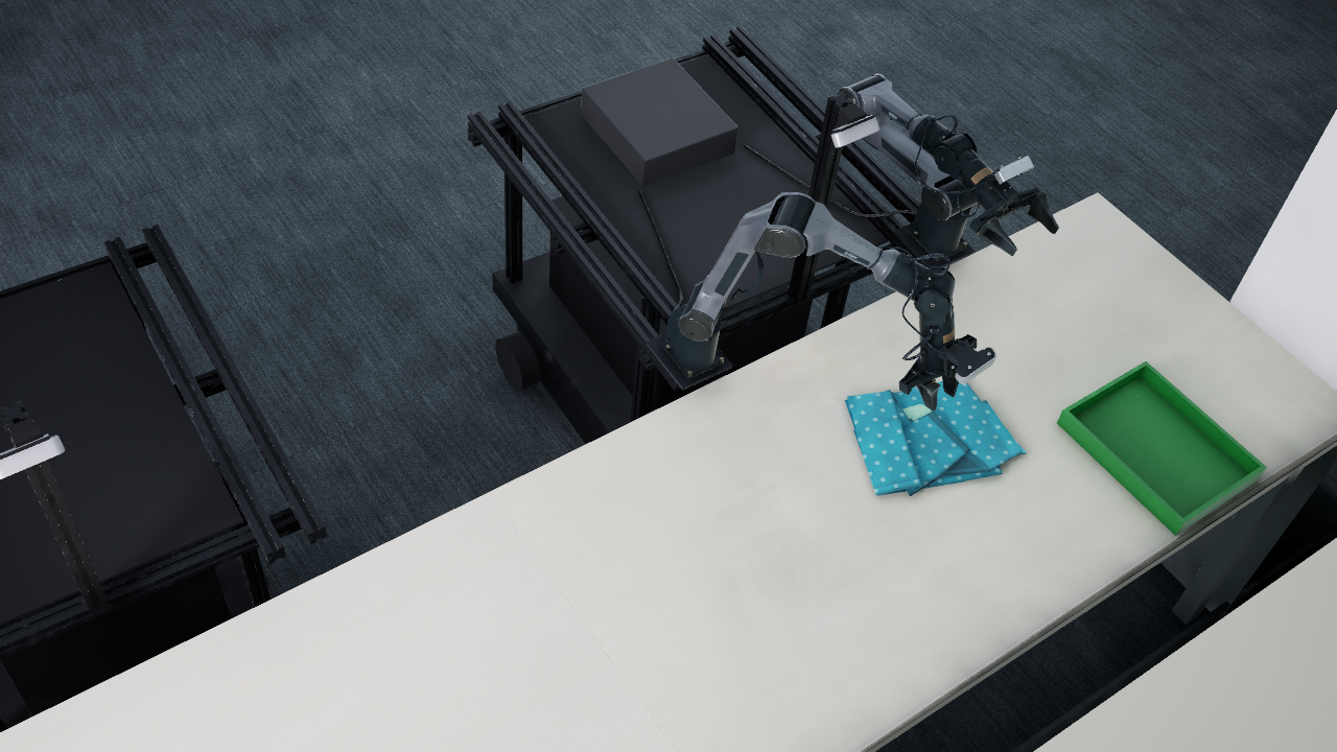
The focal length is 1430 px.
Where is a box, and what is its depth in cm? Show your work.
Location: (1166, 429)
Edges: (1100, 387), (1223, 503)
Span in the image = sqrt((1223 - 1100)^2 + (503 - 387)^2) = 169 px
Real span ≈ 29.8 cm
Distance = focal length * real span / span in the image = 1430 * 29.8 / 169 = 252.2 cm
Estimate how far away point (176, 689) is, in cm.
213.6
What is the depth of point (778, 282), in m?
2.774
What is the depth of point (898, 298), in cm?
277.3
